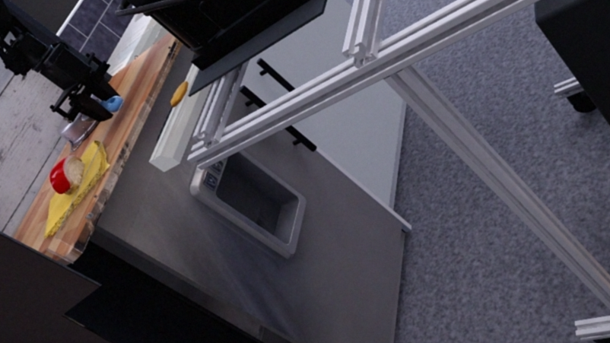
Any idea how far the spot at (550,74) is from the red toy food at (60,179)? About 90.8 centimetres.
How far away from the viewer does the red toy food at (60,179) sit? About 74.2 centimetres.
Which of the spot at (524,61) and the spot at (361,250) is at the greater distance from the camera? The spot at (524,61).
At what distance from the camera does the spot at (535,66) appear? About 121.1 centimetres.
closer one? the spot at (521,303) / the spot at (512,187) The spot at (512,187).
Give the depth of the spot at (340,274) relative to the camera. About 100.3 centimetres.
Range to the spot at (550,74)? About 116.9 centimetres.
